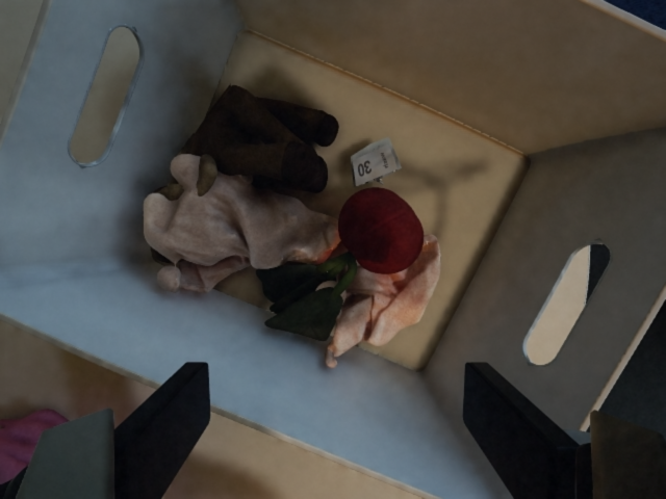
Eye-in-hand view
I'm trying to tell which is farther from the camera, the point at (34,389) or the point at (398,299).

the point at (34,389)

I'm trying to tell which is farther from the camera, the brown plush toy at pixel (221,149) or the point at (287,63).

the point at (287,63)

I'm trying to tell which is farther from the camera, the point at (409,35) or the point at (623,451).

the point at (409,35)

